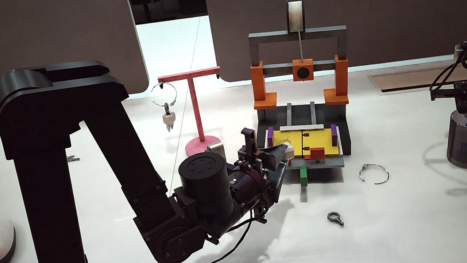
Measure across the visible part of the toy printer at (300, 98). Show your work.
Physical size ~ 35.5 cm
Endpoints: (296, 1), (304, 186)
Size in the image = sqrt((304 - 296)**2 + (186 - 1)**2) = 185 px
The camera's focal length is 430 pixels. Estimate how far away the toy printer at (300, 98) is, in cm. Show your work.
Depth = focal length * physical size / size in the image = 430 * 35.5 / 185 = 82.5 cm
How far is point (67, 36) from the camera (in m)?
1.144
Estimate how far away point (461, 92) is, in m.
0.720
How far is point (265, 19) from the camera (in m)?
1.125
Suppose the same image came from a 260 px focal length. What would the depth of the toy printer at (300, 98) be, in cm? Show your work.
Depth = focal length * physical size / size in the image = 260 * 35.5 / 185 = 49.9 cm
